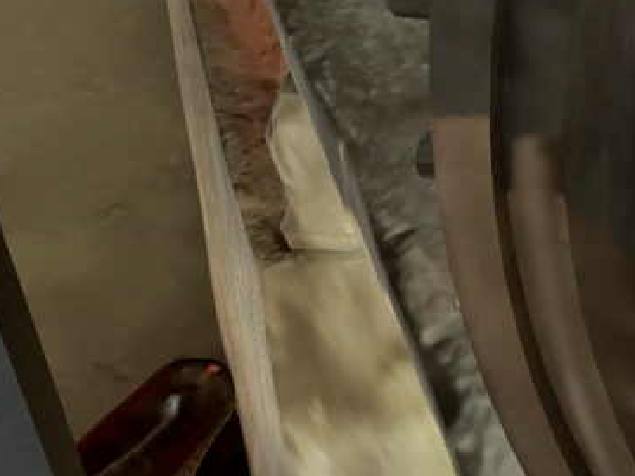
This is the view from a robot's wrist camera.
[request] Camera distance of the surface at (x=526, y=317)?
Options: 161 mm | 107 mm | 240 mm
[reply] 107 mm
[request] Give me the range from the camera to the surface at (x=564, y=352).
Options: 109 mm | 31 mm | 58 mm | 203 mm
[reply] 109 mm
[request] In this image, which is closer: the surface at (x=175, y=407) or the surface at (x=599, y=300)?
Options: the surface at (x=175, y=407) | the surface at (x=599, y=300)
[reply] the surface at (x=599, y=300)
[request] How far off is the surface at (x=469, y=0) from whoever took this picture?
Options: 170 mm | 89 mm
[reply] 89 mm
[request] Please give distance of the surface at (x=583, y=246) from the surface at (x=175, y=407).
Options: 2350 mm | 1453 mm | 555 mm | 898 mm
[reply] 898 mm
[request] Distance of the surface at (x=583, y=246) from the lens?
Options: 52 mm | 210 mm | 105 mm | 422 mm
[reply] 105 mm
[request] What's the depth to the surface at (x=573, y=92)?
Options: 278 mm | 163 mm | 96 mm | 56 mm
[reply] 96 mm
